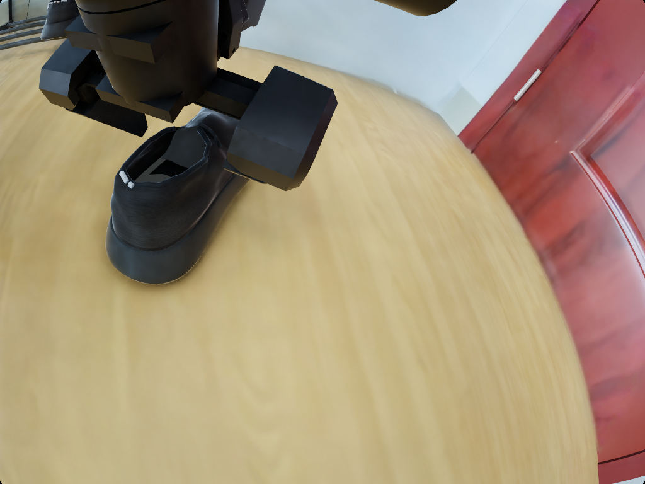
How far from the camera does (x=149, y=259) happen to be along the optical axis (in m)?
0.167

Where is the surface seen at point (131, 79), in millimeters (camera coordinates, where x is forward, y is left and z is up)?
(79, 77, 66)

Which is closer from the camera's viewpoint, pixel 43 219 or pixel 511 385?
pixel 43 219

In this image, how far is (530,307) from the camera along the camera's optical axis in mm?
391

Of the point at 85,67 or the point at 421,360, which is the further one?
the point at 421,360

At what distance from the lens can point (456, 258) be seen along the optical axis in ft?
1.190

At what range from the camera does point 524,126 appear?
1.710 ft

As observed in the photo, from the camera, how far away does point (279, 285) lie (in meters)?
0.233

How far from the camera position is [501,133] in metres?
0.586

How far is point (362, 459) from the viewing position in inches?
6.78

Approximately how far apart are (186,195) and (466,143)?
758mm

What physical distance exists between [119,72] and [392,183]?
1.217ft

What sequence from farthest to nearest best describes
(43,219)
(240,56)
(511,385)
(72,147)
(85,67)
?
1. (240,56)
2. (511,385)
3. (72,147)
4. (43,219)
5. (85,67)

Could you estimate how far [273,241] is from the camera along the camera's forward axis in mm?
256

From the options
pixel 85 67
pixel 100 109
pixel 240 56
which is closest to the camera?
pixel 85 67

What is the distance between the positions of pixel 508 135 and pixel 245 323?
734 mm

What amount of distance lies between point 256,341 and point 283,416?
6.1 centimetres

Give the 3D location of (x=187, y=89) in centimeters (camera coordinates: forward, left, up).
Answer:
(10.2, 6.1, 6.9)

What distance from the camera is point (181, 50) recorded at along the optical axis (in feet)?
0.256

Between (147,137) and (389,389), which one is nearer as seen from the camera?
(389,389)

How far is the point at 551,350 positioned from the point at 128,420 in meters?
0.602

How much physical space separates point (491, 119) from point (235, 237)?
71.9 centimetres

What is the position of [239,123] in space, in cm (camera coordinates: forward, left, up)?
(11.1, 3.7, 5.2)
